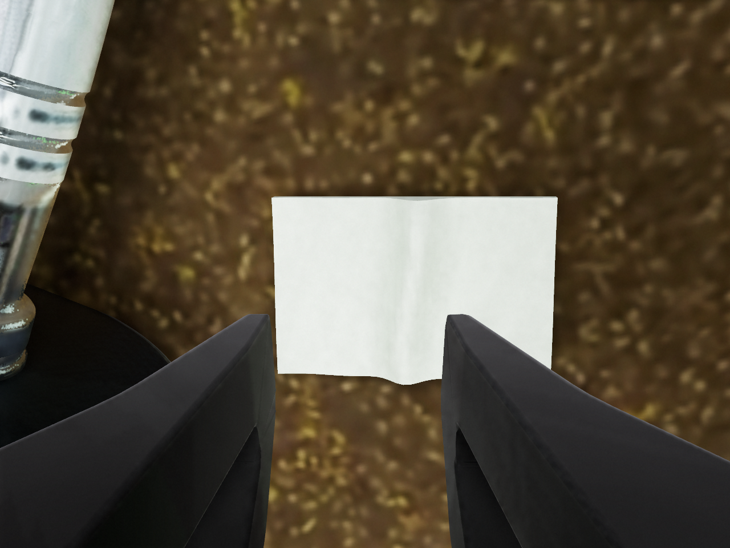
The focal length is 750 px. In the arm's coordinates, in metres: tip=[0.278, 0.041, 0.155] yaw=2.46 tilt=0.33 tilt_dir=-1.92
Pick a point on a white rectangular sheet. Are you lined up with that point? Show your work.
White rectangular sheet: pixel (332, 258)
Spot straight below the gripper: (405, 234)
Offset right in the image ≈ -0.021 m
Offset up in the image ≈ -0.008 m
Image right, in the arm's axes = (cos(yaw), sin(yaw)) = (cos(2.46), sin(2.46)) = (-0.777, 0.630)
Image up, in the arm's axes = (-sin(yaw), cos(yaw)) = (-0.630, -0.777)
Move = offset right × image right + offset up × image up = -0.021 × (-0.777, 0.630) + (-0.008) × (-0.630, -0.777) = (0.021, -0.007) m
Goal = tip + move = (0.278, 0.041) + (0.021, -0.007) = (0.299, 0.034) m
Length of the move = √(0.021² + (-0.007)²) = 0.022 m
Lined up (within 0.02 m)? 0.022 ≥ 0.02, so no
